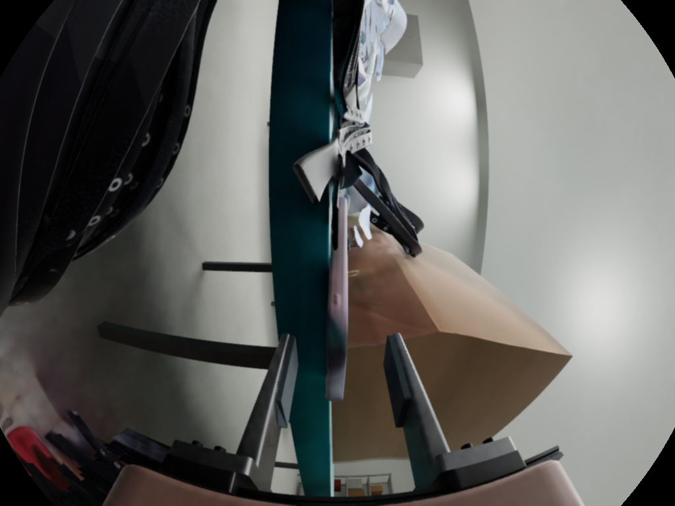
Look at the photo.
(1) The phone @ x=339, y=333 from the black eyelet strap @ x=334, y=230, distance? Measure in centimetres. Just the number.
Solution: 5.7
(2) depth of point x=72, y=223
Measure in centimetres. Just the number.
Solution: 7.4
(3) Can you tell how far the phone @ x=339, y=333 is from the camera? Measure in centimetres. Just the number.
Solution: 11.7
